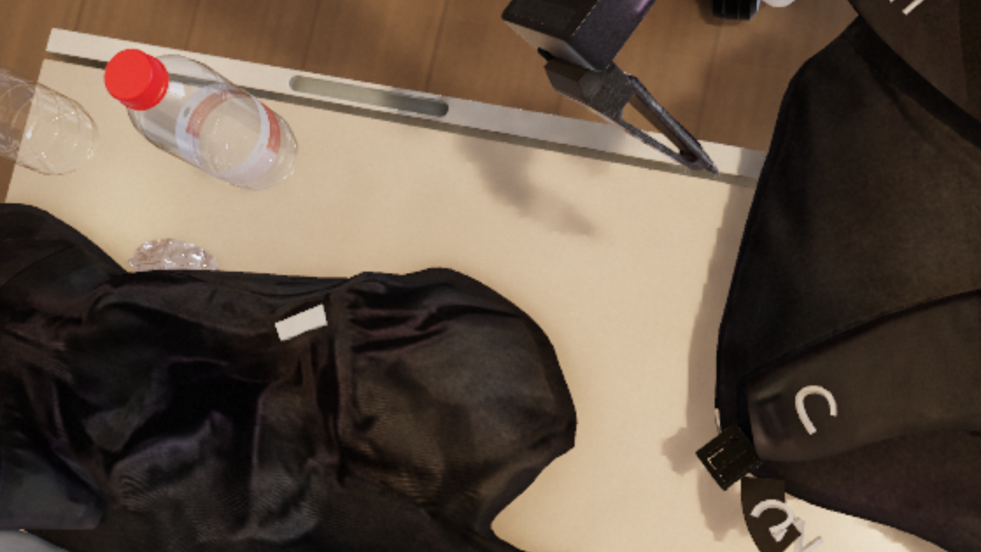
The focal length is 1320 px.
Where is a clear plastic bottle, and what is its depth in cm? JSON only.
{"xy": [27, 135], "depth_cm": 88.6}
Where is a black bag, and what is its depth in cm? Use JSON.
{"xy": [195, 470], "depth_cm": 80.3}
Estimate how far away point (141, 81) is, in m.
0.734
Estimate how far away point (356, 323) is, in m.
0.807
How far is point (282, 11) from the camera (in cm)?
167.2
